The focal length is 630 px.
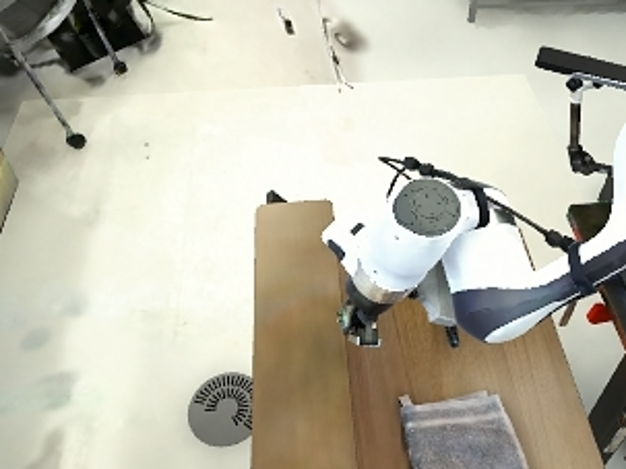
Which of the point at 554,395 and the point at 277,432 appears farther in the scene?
the point at 554,395

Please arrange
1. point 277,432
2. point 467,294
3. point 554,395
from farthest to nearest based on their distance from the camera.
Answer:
point 554,395 → point 277,432 → point 467,294

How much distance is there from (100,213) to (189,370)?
2.440ft

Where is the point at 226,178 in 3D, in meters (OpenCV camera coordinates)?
(-0.320, -0.220, 2.438)

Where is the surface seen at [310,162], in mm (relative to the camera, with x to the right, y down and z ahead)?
(0, -290, 2472)

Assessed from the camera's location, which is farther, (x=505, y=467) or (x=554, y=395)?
(x=554, y=395)

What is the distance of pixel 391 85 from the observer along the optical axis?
275.1cm

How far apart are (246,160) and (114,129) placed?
58.4 centimetres

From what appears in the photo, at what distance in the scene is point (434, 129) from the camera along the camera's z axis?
8.396 ft

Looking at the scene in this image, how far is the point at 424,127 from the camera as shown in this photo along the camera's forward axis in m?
2.570

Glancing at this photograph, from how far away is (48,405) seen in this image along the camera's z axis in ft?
6.269

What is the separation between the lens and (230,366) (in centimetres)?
194.7

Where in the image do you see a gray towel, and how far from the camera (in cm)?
(470, 434), 101.9 cm

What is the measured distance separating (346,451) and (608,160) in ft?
6.432

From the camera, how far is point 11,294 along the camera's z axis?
2160mm

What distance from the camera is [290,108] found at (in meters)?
2.682

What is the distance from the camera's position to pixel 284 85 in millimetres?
2781

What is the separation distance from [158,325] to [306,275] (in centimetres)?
106.9
